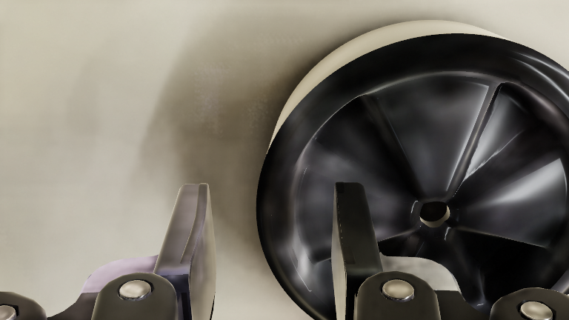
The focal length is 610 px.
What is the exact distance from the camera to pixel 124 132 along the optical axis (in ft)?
0.547

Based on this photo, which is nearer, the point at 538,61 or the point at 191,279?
the point at 191,279

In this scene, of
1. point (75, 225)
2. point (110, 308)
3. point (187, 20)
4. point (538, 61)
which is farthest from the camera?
point (75, 225)

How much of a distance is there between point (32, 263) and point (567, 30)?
0.165m

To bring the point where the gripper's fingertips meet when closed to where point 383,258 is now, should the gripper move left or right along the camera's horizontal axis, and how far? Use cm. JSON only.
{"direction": "right", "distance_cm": 2.0}

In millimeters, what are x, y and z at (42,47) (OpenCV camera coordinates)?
(-63, -29, 157)

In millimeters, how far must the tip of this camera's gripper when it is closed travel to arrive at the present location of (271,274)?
52

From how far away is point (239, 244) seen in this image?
0.181 metres

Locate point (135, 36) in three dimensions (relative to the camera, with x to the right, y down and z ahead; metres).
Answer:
(-0.038, -0.032, 0.156)

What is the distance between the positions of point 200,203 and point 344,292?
3.6 centimetres

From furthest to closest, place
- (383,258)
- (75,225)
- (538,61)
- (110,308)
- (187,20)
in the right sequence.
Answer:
1. (75,225)
2. (187,20)
3. (538,61)
4. (383,258)
5. (110,308)

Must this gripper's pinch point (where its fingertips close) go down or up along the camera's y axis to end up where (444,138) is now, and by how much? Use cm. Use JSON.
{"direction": "up", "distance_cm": 1.8}

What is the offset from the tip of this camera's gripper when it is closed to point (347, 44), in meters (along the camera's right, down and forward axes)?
(0.019, -0.042, 0.014)

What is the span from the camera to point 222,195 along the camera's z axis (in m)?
0.174

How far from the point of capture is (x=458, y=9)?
153mm

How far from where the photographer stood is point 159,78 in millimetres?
160

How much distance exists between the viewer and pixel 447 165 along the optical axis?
14.0cm

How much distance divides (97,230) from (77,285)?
2.1 cm

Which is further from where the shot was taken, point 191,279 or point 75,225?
point 75,225

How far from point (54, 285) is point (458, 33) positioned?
5.50 inches

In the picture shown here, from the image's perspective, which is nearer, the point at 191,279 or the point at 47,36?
the point at 191,279

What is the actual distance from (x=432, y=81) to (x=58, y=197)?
0.110 metres

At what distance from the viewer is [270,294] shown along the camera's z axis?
0.616 feet

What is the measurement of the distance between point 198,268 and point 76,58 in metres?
0.078

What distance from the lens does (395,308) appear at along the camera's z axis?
3.43 inches

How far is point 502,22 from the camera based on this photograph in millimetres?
154

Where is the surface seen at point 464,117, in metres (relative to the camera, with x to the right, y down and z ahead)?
(0.041, -0.010, 0.137)
